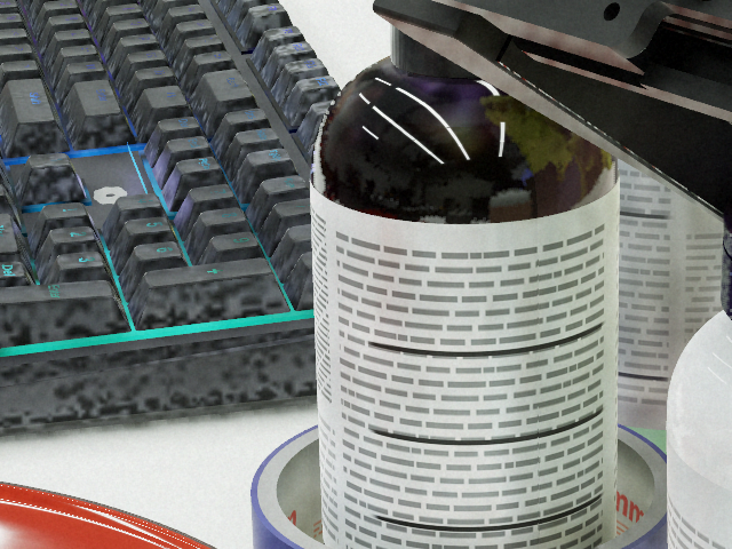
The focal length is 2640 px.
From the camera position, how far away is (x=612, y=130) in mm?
383

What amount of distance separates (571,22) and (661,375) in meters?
0.273

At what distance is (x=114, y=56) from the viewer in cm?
82.7

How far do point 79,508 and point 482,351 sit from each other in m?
0.096

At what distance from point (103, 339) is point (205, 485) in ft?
0.165

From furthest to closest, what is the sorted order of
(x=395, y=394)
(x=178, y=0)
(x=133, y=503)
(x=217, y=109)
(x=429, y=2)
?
(x=178, y=0)
(x=217, y=109)
(x=133, y=503)
(x=395, y=394)
(x=429, y=2)

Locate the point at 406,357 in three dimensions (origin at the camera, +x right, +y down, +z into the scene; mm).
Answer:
(8, 15, 491)

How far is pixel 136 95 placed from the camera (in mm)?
784

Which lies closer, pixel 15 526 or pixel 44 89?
pixel 15 526

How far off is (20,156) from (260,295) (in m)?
0.148

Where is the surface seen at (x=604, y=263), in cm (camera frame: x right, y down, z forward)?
(4.5, -0.2, 49.7)

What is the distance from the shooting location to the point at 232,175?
2.371ft

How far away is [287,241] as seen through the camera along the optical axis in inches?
25.80

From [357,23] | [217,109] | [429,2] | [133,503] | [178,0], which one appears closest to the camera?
[429,2]

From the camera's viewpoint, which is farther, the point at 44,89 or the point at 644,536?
the point at 44,89

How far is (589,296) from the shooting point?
0.495 m

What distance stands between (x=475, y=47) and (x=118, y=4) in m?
0.517

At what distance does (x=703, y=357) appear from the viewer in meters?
0.392

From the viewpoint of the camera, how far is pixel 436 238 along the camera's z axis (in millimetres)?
481

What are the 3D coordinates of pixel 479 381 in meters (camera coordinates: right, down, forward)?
(0.021, 0.020, 0.490)

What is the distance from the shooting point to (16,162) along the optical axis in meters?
0.752

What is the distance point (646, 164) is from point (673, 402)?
0.118 ft

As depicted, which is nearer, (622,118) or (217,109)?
(622,118)
